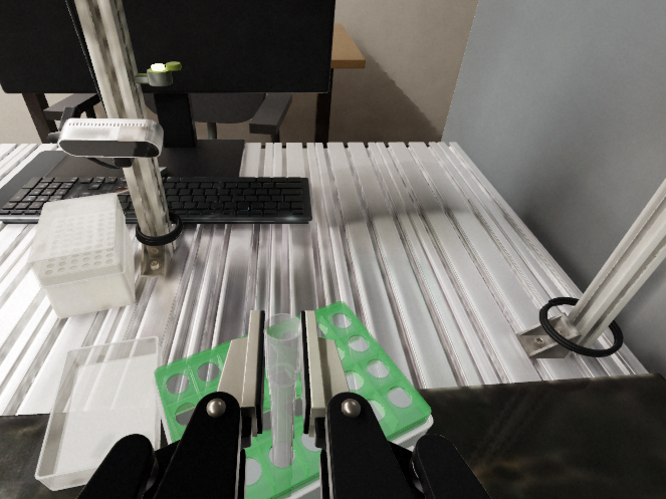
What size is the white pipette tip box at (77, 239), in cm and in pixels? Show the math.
Physical size ≈ 13.5 cm
Opposite edges: (69, 199), (92, 312)
Size in pixels = √((92 − 69)² + (312 − 199)²) = 115 px
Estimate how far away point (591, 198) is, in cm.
45.2
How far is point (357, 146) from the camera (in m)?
0.758
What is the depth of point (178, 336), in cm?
40.2
